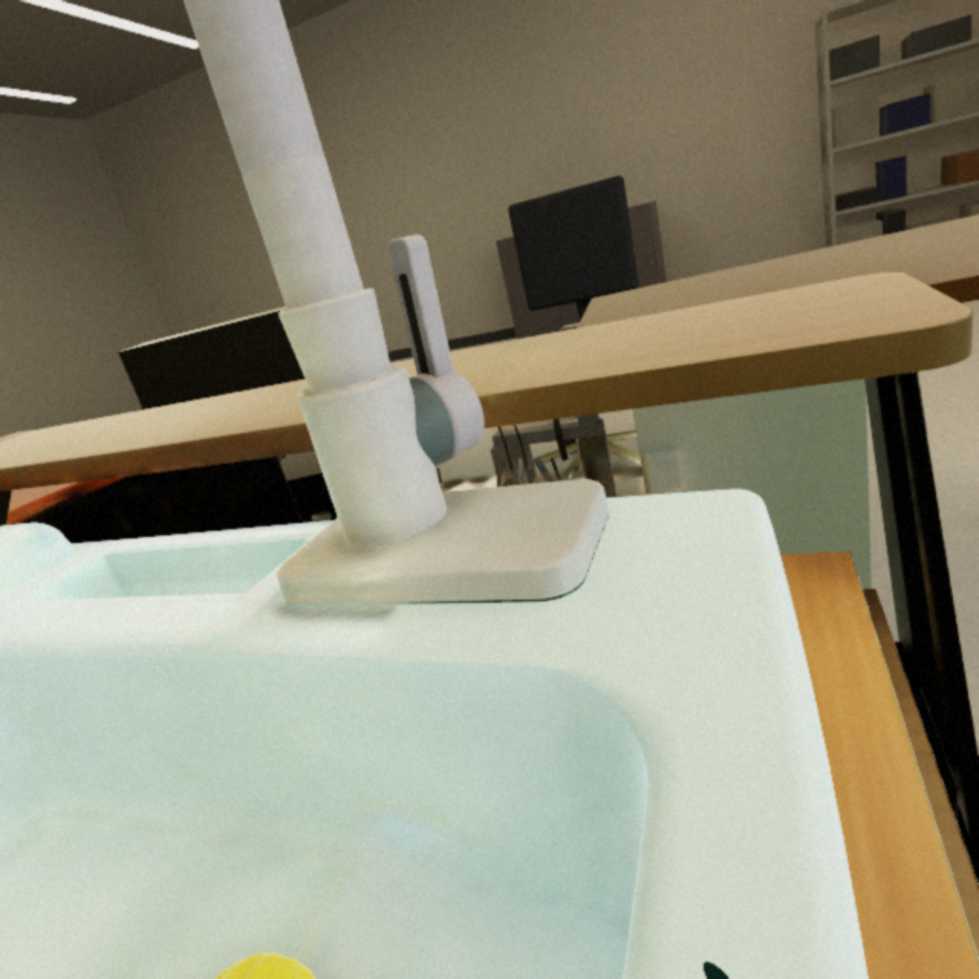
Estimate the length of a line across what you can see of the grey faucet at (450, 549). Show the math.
Physical span ≈ 8.2 cm
Opposite edges: (281, 565), (600, 536)
Span in pixels = √((600 - 281)² + (565 - 536)²) = 320 px
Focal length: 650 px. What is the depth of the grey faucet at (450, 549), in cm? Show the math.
Distance from the camera = focal length · physical span / span in pixels = 650 · 8.2 / 320 = 16.7 cm
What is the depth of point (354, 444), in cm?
15.6
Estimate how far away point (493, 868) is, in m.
0.14
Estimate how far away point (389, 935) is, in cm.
14.0
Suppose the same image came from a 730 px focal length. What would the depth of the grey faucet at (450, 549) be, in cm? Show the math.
Distance from the camera = focal length · physical span / span in pixels = 730 · 8.2 / 320 = 18.7 cm
